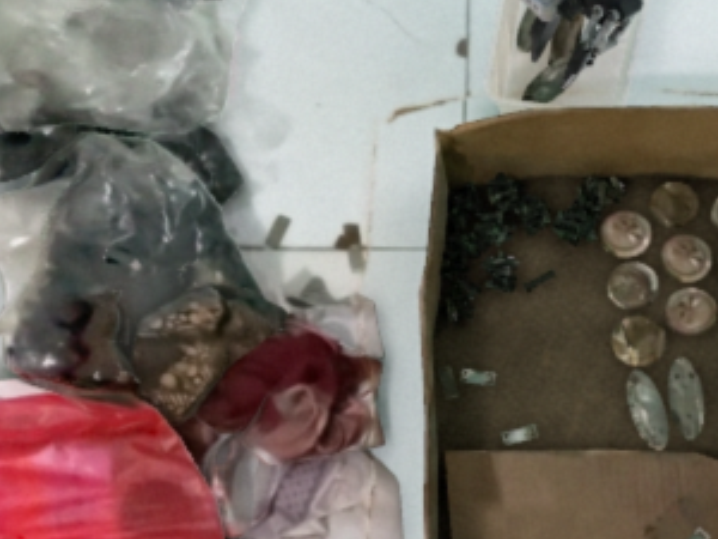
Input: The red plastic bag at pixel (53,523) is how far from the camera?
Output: 1.29 meters
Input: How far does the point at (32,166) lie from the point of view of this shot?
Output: 1.49 meters
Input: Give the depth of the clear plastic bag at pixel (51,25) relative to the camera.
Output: 1.47 meters
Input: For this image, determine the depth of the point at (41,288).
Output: 1.43 meters
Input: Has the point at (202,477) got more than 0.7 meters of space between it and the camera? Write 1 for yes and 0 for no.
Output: 1
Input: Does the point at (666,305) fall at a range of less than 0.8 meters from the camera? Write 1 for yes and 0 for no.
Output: 0
